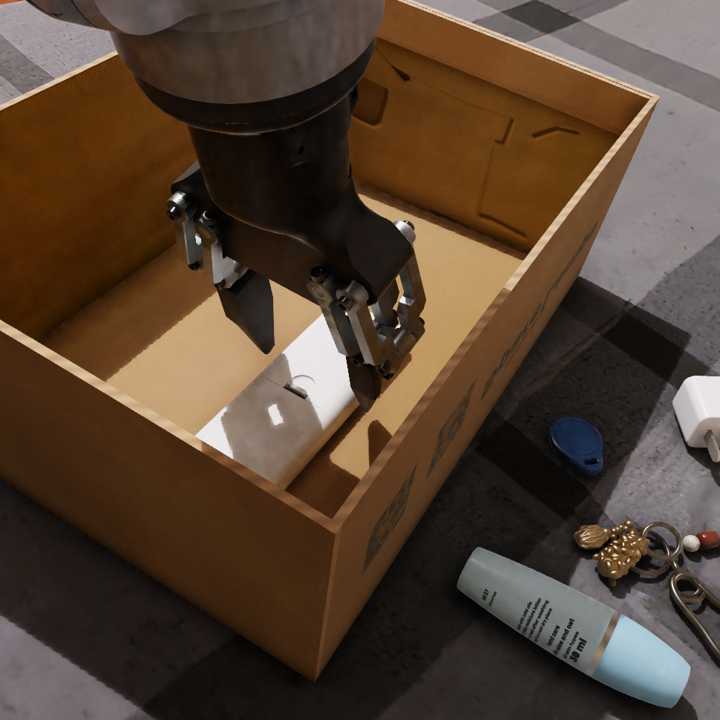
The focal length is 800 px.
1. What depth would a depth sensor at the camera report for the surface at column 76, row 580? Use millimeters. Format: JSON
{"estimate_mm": 315}
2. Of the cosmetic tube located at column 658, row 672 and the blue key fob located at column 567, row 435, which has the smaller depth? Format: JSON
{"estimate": "cosmetic tube"}
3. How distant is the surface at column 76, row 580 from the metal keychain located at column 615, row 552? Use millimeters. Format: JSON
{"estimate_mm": 222}
